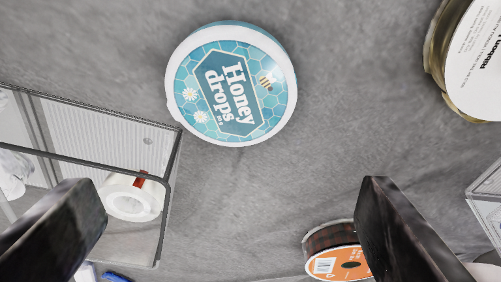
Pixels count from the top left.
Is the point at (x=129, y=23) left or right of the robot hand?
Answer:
left
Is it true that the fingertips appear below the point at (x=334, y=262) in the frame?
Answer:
no
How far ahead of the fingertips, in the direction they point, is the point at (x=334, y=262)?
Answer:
89 mm
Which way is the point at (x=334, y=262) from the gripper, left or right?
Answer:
right
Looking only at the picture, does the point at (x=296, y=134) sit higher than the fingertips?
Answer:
yes
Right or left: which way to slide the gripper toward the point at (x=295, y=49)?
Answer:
right
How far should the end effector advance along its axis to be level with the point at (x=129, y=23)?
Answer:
74 mm
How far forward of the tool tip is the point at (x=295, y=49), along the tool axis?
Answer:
74 mm
